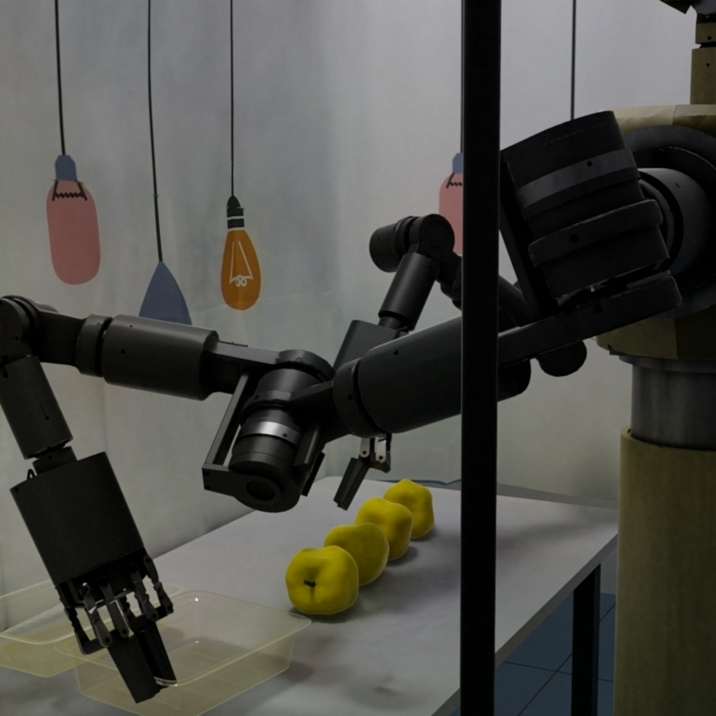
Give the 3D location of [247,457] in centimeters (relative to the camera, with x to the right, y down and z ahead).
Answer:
(-9.0, 8.1, 101.3)

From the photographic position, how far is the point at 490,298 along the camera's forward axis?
28.91 inches

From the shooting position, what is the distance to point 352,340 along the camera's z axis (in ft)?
4.720

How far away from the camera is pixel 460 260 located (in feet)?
5.136

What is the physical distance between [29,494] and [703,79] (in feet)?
2.435

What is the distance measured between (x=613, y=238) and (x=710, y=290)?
0.811 feet

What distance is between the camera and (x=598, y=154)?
2.840ft

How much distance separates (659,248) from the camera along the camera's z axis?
87.5 cm

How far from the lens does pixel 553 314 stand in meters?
0.933

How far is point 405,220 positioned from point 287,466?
58.0 centimetres

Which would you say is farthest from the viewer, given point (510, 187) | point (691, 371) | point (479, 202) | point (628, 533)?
point (628, 533)

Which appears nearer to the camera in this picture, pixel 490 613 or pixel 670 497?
pixel 490 613

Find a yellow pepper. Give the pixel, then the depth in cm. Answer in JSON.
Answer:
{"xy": [329, 574], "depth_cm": 136.8}

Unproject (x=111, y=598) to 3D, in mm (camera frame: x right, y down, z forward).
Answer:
(-214, 208, 1080)

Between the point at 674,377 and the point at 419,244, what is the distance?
38.6 cm

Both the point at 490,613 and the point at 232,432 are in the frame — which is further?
the point at 232,432

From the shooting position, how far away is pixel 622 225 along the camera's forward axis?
2.810ft

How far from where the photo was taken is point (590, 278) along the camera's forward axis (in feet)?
2.838
